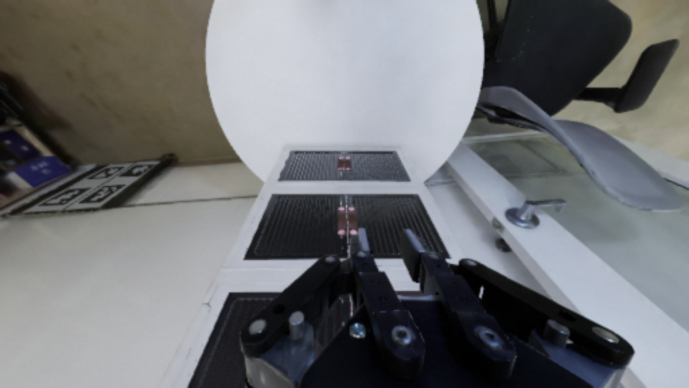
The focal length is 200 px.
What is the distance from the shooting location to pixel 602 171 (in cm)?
61.0

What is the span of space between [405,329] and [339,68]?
725 millimetres

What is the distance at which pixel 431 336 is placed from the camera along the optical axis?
0.230 ft

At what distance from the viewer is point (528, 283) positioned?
2.143ft

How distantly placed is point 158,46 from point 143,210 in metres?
0.947

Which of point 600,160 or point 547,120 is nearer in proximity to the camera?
point 547,120

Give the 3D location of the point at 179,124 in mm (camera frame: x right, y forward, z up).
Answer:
(-1173, 1448, 493)

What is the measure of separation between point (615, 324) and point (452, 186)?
28.38 inches

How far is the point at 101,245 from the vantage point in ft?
3.051

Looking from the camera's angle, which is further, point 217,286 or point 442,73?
point 442,73

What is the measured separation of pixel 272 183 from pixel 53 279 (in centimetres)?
103.8

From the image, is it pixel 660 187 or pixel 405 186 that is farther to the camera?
pixel 660 187

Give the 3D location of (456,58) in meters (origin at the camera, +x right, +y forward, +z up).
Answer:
(0.349, 0.631, 0.419)

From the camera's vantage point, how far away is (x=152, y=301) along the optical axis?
70.1cm

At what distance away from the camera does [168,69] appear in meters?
1.246

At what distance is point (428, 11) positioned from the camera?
0.564 meters

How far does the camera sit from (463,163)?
0.995 meters
